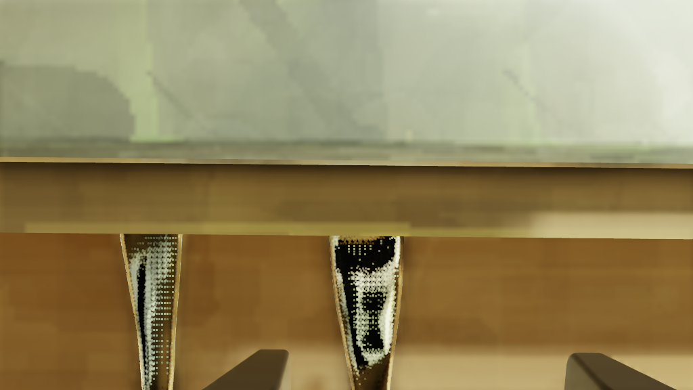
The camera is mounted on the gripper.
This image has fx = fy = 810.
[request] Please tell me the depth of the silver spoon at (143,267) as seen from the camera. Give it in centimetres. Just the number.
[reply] 25.3
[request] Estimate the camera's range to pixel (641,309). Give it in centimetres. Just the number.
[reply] 25.4
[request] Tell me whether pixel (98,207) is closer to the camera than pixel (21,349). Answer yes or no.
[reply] yes
